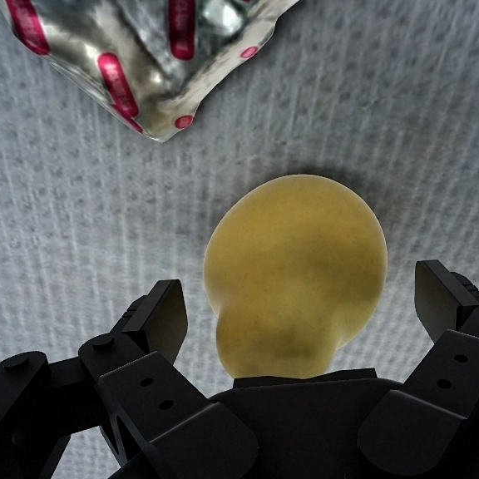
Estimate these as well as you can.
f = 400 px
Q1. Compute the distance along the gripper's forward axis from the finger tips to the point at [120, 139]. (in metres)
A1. about 0.035 metres

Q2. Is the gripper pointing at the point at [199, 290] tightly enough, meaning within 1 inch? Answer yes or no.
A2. no

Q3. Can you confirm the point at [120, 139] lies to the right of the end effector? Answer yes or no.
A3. no

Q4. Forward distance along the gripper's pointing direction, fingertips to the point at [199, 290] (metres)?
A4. about 0.056 metres

